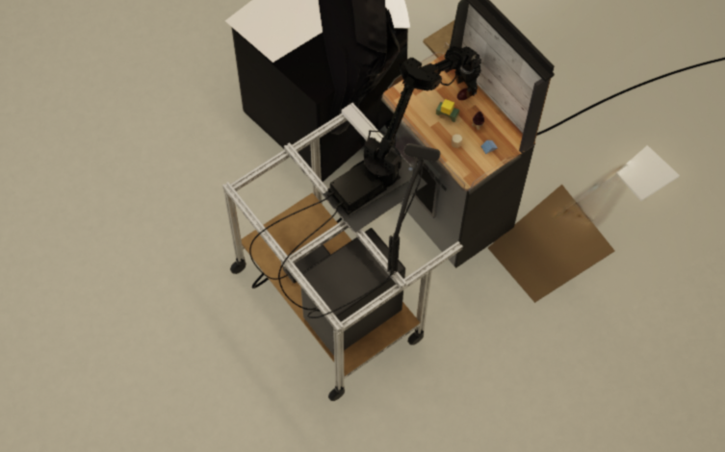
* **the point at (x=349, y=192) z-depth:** 3.55 m.
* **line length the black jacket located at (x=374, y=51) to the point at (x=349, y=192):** 0.54 m.
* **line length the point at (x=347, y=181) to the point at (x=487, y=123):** 0.47 m.
